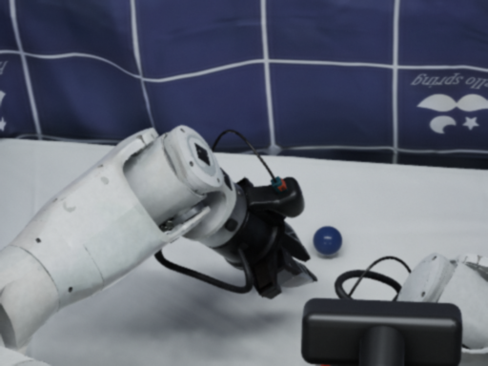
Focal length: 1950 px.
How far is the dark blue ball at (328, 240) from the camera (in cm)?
221.0
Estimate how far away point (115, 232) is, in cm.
189.5
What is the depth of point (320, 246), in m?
2.266
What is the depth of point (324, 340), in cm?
149.9
